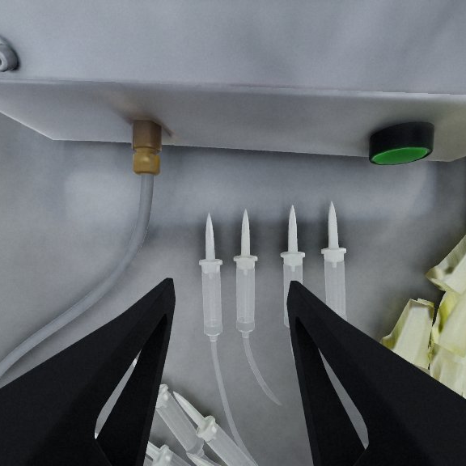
Is the arm lined up on the spot at pixel (457, 140), give or take 5 centimeters? Answer yes or no. no
How far are the gripper fingertips from the translucent hose? (in centimetres) 9.1
In which lateral direction, left or right, does the spot at pixel (0, 302) sit relative to the gripper? left
Still short of the spot at pixel (0, 302) after the jaws advance 7 centimeters straight ahead? Answer yes or no. no
From this vantage point, how far off is the spot at pixel (457, 140)? (in centimetres) 12.9
What's the vertical misalignment between the gripper heading and the spot at pixel (0, 302), seen in the wrist cam? (in centimetres) 5.0 down
